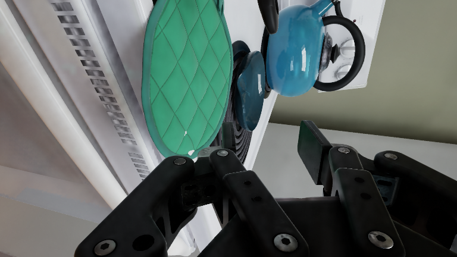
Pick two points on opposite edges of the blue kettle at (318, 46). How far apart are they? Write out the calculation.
Real size ≈ 20.2 cm
Endpoints: (266, 54), (364, 40)
Size in pixels = √((364 - 266)² + (54 - 40)²) = 99 px
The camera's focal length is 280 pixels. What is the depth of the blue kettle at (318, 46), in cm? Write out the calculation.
Depth = focal length · real size / size in pixels = 280 · 20.2 / 99 = 57.1 cm
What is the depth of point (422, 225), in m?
0.108
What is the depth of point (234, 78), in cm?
42.9
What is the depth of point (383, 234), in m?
0.074
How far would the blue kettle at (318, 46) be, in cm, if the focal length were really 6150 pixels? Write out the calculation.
Depth = focal length · real size / size in pixels = 6150 · 20.2 / 99 = 1254.8 cm
